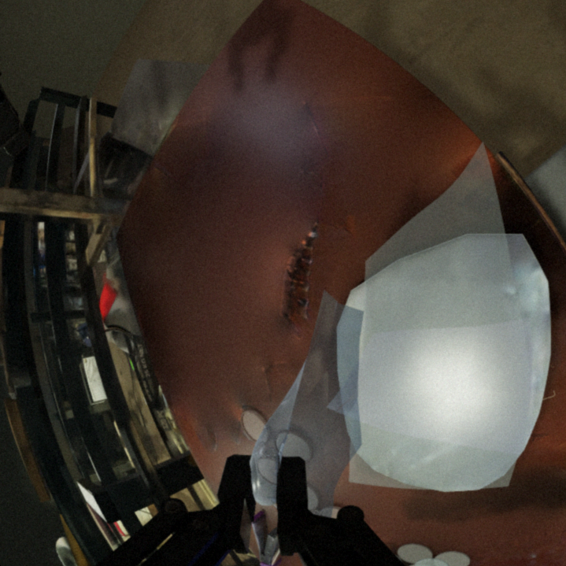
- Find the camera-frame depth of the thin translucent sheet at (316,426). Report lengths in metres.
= 0.131
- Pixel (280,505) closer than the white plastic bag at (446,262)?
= yep
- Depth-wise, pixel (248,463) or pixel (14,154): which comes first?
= pixel (248,463)
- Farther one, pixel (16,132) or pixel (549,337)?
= pixel (549,337)
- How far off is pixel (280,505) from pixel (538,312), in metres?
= 0.173
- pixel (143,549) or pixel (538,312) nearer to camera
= pixel (143,549)
